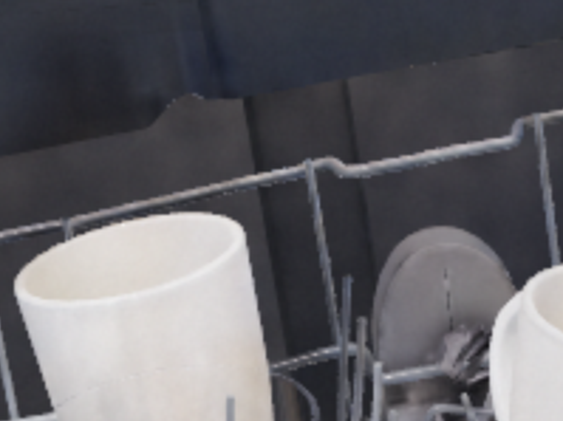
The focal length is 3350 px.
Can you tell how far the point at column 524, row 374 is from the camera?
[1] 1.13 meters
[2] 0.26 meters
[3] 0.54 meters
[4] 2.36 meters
1
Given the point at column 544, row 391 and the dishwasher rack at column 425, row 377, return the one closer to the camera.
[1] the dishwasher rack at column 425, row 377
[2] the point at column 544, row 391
2
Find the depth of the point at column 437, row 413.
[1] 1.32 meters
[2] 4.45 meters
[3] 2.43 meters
1
